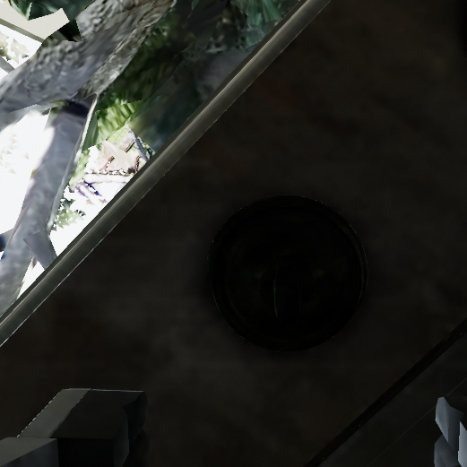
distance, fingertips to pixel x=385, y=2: 15cm
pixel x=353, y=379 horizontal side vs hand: right
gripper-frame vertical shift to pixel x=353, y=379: down: 4cm
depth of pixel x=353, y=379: 19cm
